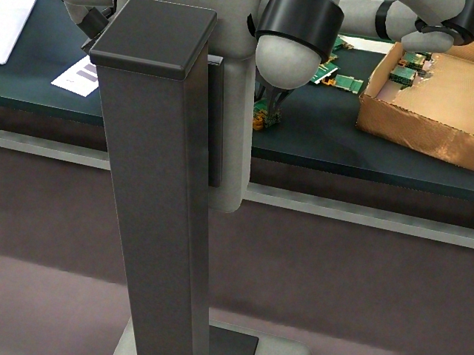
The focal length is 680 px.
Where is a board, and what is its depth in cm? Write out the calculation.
Pixel: (400, 71)
Edges: (396, 66), (416, 72)
Apparent span = √((416 - 396)² + (72 - 66)²) = 21 px
True span ≈ 4.6 cm
Distance from the camera = focal length × true span / apparent span = 680 × 4.6 / 21 = 149.0 cm
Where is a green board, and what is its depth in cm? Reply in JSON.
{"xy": [262, 107], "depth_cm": 138.4}
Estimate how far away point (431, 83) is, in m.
1.504
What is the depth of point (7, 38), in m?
1.592
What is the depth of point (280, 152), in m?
1.344
